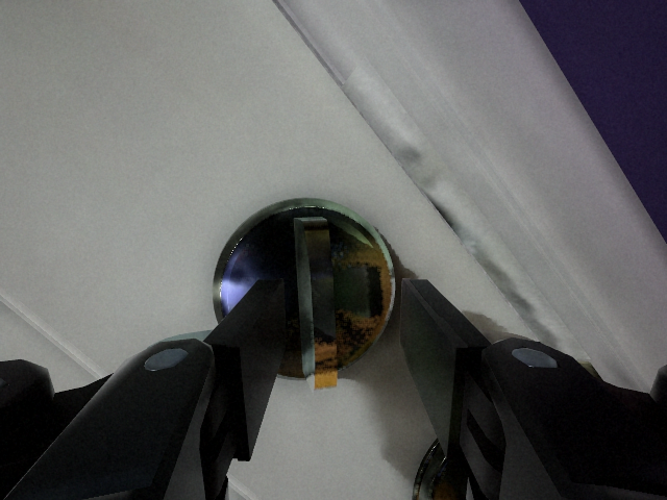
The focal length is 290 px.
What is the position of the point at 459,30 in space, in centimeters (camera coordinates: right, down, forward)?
(3.6, -6.3, 8.2)

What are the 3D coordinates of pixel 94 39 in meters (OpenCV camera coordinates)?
(-0.069, -0.061, 0.082)

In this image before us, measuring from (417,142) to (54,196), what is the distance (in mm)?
111

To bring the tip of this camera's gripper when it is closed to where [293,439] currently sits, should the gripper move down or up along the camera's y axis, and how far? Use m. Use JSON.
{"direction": "down", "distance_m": 0.049}

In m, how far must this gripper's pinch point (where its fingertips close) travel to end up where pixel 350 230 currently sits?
0.027

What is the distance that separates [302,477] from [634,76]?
8.17 inches

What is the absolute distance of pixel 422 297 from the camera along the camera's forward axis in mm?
67

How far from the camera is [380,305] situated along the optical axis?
0.320 feet

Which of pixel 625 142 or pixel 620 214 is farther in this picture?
pixel 625 142

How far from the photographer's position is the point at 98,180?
0.084 meters

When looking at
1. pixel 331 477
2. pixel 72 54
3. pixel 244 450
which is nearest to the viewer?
pixel 244 450

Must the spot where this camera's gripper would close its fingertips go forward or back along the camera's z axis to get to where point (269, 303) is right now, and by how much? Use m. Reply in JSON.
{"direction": "back", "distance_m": 0.020}

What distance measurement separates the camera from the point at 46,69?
0.080 m

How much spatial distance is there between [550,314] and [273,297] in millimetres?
107

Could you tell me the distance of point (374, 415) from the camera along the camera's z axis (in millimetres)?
107

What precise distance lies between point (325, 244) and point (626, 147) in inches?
5.62

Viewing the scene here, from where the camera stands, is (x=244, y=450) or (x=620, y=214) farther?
(x=620, y=214)

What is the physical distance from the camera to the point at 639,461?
23 millimetres

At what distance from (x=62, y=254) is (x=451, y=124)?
0.121 m

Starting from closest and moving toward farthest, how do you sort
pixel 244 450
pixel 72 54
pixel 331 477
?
pixel 244 450 < pixel 72 54 < pixel 331 477

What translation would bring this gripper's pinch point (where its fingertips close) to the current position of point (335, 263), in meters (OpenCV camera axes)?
(-0.002, -0.014, 0.008)

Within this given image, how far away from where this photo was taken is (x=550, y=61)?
3.48 inches

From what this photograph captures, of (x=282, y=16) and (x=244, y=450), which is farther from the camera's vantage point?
(x=282, y=16)

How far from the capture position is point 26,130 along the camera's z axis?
3.15 inches

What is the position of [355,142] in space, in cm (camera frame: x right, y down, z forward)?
(0.8, -3.7, 9.9)

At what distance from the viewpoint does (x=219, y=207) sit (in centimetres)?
9.2
